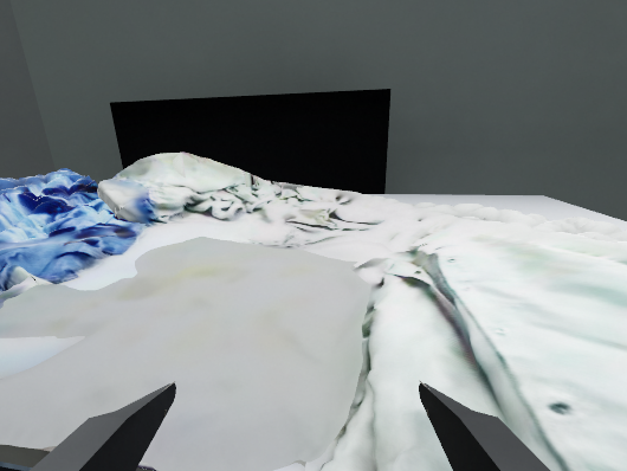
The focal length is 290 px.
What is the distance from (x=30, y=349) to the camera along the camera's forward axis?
1.420 feet

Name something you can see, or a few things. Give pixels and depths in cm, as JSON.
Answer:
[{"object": "white shirt", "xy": [253, 353], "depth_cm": 38.1}, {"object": "blue shirts", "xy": [38, 194], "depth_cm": 103.5}]

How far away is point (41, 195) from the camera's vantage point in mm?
1006

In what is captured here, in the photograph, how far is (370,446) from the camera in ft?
0.923

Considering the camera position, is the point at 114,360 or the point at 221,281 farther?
the point at 221,281

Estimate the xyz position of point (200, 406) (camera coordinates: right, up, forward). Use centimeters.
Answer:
(-12.1, -18.2, 31.3)

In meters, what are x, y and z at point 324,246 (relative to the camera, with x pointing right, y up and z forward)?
(0.030, -0.032, 0.828)

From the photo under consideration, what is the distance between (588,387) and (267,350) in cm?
31.9

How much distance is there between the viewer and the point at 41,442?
0.298 meters

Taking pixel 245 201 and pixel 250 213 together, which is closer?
pixel 250 213

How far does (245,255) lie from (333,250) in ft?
0.780

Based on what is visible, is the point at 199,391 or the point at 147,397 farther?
the point at 199,391

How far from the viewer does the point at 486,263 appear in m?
0.479

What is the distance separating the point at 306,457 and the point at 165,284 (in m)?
0.414

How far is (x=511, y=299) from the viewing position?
374mm

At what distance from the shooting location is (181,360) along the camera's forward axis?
0.371m

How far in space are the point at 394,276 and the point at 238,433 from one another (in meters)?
0.372

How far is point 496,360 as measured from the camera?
28.9 centimetres
